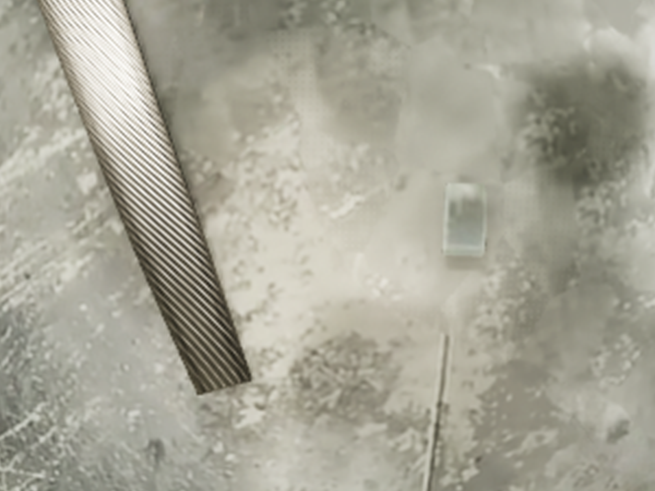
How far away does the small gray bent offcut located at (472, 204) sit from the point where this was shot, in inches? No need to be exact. About 7 inches
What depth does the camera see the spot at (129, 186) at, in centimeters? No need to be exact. About 18 centimeters
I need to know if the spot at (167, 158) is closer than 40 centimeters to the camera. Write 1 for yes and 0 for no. 1
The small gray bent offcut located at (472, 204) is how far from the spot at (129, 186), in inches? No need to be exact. About 4 inches
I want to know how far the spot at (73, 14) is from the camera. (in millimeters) About 171 millimeters
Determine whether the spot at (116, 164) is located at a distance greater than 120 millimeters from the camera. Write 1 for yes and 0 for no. 1
